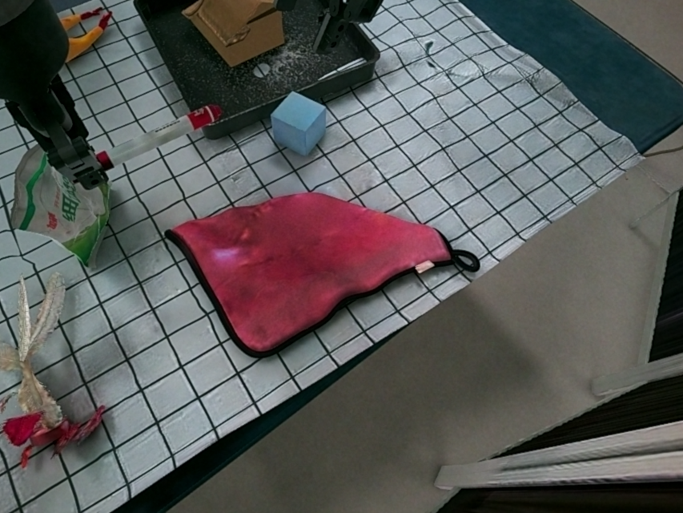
* **excess range of the pink cloth at (310,239) relative to the spot at pixel (43,39):** 30.5 centimetres.
* **the light blue cube at (301,123) distance from the spot at pixel (95,35):** 36.4 centimetres.
* **range offset the spot at pixel (452,493) behind the spot at pixel (95,35):** 24.5 centimetres.
* **lens-to-light blue cube at (301,123) distance:** 59.7 centimetres.
* **nearest to cam (the spot at pixel (321,68)|the spot at pixel (477,259)):** The spot at pixel (477,259).
* **viewer distance to the spot at pixel (2,345):** 44.6 centimetres.
* **camera-to-spot at pixel (259,314) distance:** 52.9 centimetres.
